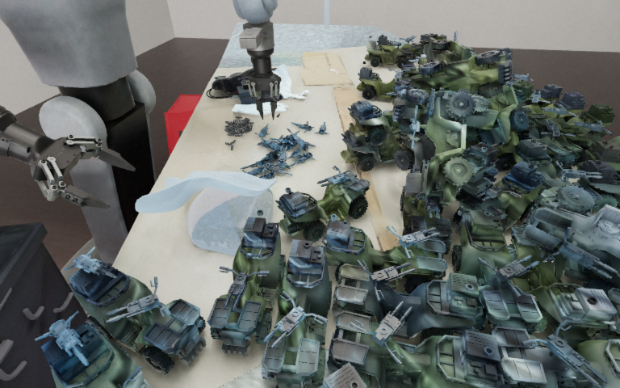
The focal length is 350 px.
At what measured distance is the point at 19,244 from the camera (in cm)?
56.5

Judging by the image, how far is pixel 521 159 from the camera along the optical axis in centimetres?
77.9

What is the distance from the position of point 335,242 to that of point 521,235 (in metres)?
0.31

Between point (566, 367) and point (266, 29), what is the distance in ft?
2.79

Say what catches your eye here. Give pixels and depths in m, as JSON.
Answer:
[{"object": "green toy vehicle", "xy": [372, 82], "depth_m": 1.198}]

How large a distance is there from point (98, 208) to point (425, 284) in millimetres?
911

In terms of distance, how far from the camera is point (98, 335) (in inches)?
17.49

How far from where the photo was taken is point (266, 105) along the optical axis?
3.913 feet

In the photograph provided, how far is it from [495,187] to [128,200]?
0.94 metres

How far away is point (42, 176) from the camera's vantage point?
20.03 inches

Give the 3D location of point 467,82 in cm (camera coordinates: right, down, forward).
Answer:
(32.3, -23.0, 72.3)

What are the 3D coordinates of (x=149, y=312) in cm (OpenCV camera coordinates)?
(-21.7, 16.0, 47.6)

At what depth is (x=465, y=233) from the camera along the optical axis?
595 mm

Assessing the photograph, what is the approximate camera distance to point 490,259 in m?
0.56

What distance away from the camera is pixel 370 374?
1.380 ft

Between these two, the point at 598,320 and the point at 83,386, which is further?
the point at 598,320

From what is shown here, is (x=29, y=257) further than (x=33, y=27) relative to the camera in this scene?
No

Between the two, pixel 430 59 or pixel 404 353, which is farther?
pixel 430 59
